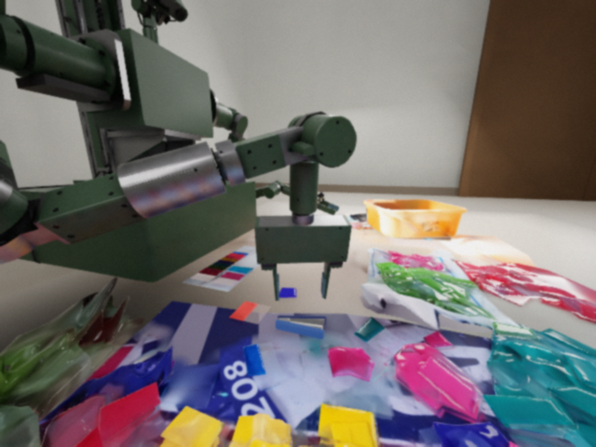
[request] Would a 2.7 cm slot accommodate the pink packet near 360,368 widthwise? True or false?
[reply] false
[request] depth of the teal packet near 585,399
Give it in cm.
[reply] 27.9
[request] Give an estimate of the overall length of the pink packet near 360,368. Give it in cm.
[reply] 6.9
